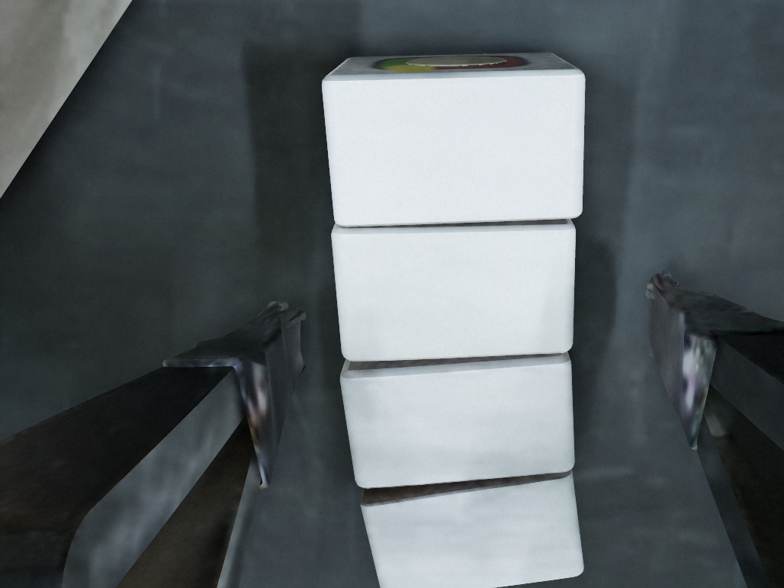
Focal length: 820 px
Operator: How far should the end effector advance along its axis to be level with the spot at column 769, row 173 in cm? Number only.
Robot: 2.0
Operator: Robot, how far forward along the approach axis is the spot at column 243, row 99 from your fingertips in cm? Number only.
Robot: 2.4
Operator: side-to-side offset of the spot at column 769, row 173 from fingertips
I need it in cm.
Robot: right by 5.8
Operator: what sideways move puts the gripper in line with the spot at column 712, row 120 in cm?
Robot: right by 4.6
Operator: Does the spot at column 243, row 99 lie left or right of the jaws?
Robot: left
